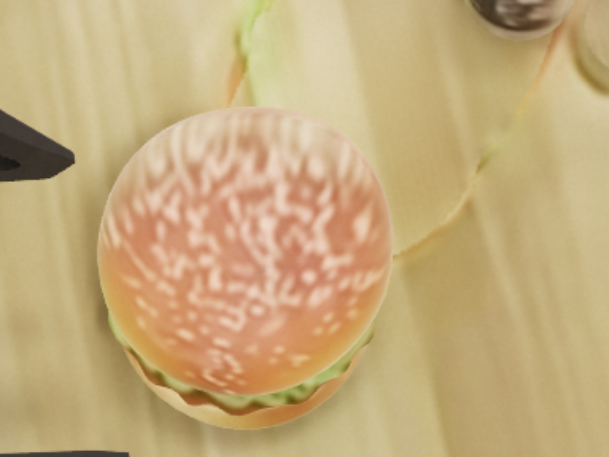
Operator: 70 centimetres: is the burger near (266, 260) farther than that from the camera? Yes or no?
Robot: no
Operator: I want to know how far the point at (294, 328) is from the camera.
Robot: It's about 47.5 centimetres away.
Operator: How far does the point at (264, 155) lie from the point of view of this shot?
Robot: Its depth is about 48.4 centimetres.
